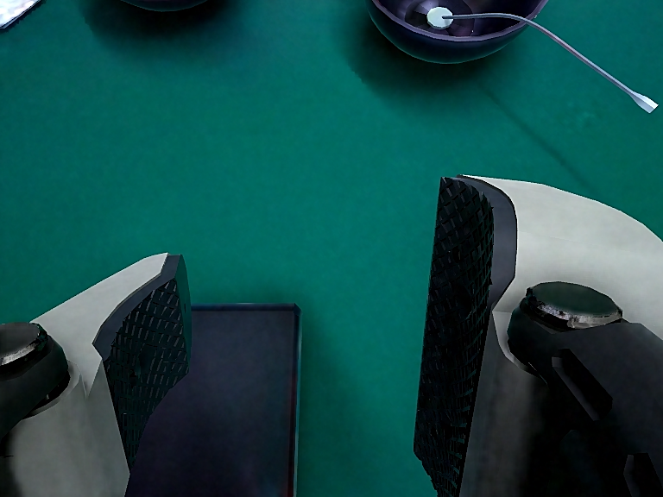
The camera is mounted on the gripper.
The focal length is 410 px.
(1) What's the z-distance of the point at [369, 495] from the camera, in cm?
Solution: Around 13.8 centimeters.
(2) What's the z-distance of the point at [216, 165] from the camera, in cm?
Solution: Around 17.6 centimeters.
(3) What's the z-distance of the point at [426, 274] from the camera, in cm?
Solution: Around 16.1 centimeters.
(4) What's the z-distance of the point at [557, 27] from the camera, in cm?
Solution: Around 19.6 centimeters.
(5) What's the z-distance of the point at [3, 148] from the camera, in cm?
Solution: Around 17.9 centimeters.
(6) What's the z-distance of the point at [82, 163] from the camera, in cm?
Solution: Around 17.7 centimeters.
